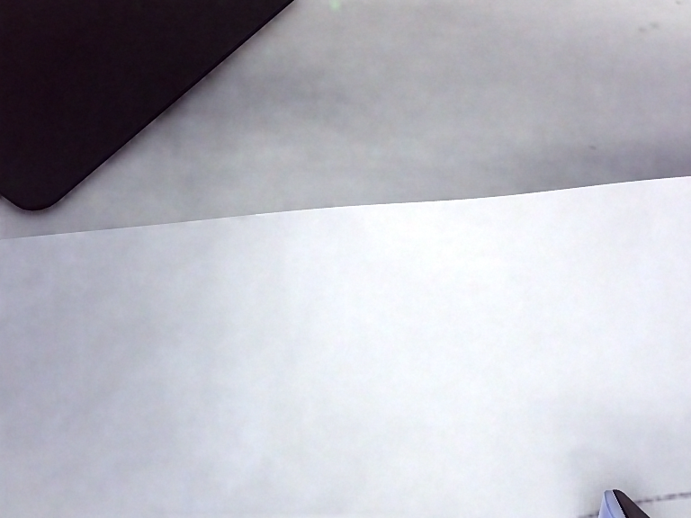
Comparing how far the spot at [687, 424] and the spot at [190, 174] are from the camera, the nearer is the spot at [687, 424].
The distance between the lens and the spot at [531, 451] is 11.3 centimeters.
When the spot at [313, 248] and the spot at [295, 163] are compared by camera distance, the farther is the spot at [295, 163].
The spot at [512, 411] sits 11.4 centimeters from the camera.
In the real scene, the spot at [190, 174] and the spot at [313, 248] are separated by 8.4 centimeters, point to point.
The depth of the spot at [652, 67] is 21.5 centimeters.
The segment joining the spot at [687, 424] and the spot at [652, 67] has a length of 13.3 centimeters.
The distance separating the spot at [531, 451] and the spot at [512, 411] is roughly 0.6 centimeters.
